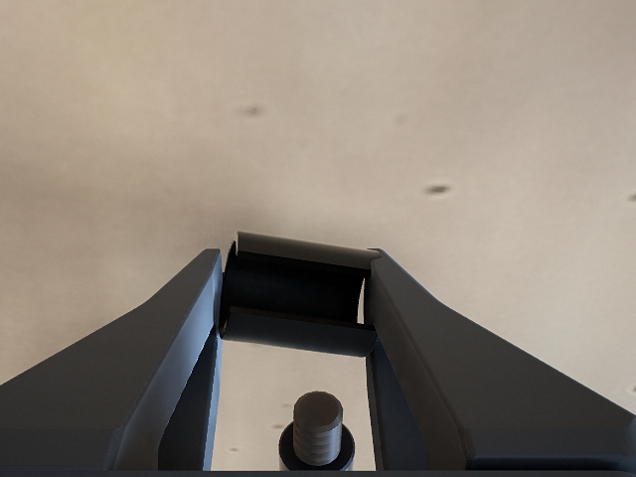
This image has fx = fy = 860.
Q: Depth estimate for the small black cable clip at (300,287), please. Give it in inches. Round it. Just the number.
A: 6
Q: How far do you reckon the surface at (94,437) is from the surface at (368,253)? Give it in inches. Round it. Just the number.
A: 3
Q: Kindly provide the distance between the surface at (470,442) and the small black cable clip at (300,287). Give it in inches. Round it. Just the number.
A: 3
